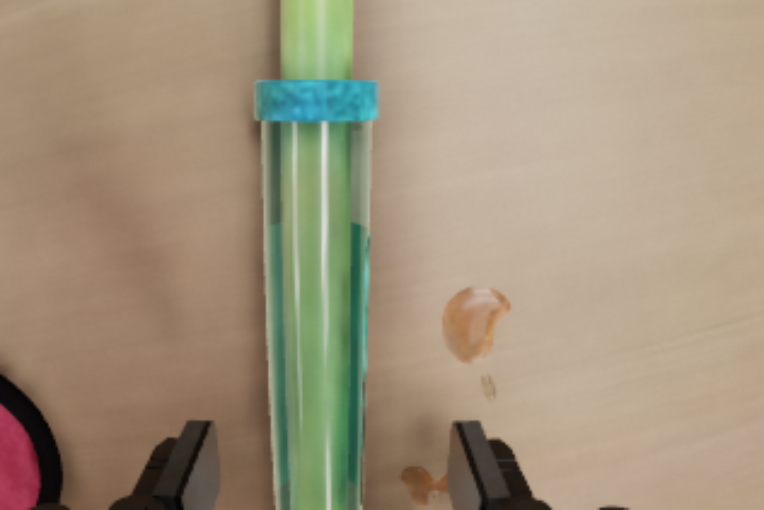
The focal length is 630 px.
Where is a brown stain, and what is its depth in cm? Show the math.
Location: (475, 315)
Edges: (454, 357), (487, 288)
Apparent size = √((487 − 454)² + (357 − 288)²) = 76 px
True size ≈ 2.4 cm
Depth = focal length × true size / apparent size = 630 × 2.4 / 76 = 19.9 cm
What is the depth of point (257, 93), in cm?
14.6
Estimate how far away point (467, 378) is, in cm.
19.1
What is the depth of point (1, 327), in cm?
18.4
